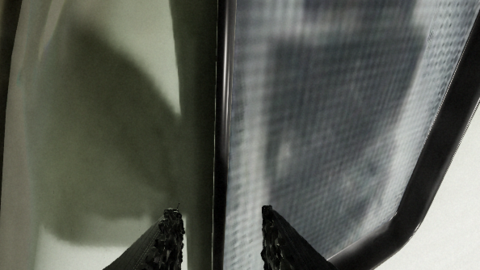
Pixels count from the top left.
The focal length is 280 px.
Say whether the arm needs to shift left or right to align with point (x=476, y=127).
Right, no doubt.
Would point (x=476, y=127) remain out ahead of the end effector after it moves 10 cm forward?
yes
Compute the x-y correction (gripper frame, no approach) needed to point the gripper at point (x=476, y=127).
It's 26.0 cm right and 4.6 cm down.
